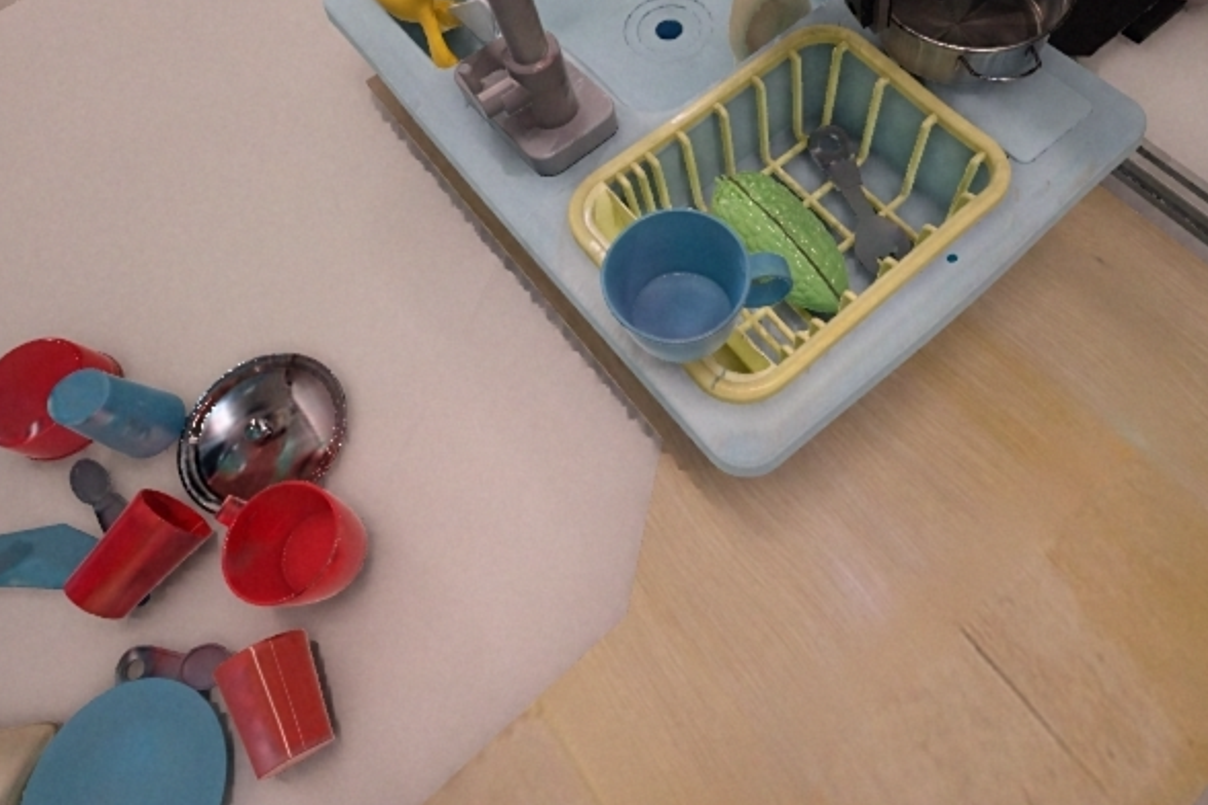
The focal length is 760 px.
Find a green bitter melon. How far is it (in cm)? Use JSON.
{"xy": [808, 239], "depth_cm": 37.4}
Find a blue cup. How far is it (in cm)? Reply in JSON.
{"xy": [699, 304], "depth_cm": 33.4}
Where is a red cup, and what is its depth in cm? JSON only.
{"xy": [300, 559], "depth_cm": 40.5}
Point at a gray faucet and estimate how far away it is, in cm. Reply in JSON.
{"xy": [518, 64], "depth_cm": 33.9}
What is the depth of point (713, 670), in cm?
35.8
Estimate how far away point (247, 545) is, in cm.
38.6
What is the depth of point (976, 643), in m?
0.354
